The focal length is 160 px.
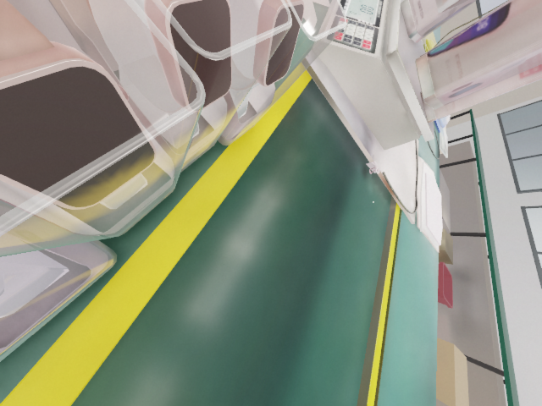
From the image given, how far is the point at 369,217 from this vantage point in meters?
0.402

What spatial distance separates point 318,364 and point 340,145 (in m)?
0.407

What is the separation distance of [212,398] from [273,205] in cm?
22.1

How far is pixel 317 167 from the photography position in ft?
1.015

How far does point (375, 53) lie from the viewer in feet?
0.912

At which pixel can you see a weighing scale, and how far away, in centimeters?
(409,85), 29.3 centimeters

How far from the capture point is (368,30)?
299 millimetres

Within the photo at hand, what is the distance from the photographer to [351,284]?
32.7 centimetres

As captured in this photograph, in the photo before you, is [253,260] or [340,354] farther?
[340,354]

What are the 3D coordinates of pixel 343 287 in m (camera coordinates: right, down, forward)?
(0.138, 0.161, 0.311)

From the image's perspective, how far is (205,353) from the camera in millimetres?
169

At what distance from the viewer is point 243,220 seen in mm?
211

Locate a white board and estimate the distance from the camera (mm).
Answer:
[399,175], 482 mm

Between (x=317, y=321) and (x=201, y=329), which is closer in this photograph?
(x=201, y=329)

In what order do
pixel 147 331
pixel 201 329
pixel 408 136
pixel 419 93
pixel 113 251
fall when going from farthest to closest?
pixel 408 136 > pixel 419 93 > pixel 201 329 > pixel 147 331 > pixel 113 251

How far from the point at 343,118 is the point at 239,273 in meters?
0.356

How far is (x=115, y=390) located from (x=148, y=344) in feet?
0.106

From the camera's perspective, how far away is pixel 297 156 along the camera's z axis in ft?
0.927

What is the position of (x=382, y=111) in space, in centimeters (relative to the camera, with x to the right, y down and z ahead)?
(23.8, -19.6, 34.8)
